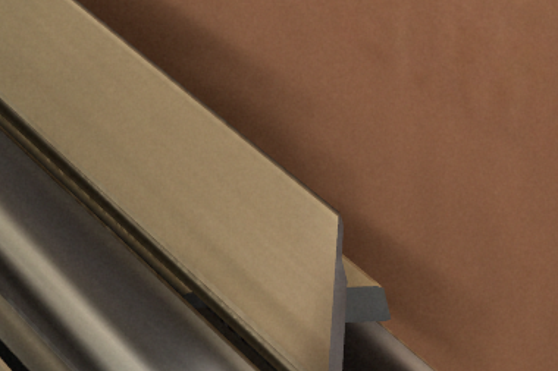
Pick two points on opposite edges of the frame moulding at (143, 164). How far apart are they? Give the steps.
Physical span: about 2.9 cm
Edges: (102, 209), (202, 101)
Span in the image = sqrt((202 - 102)^2 + (209 - 101)^2) = 147 px
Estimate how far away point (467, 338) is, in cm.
27.5
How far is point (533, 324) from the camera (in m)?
0.251
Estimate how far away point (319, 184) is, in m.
0.280
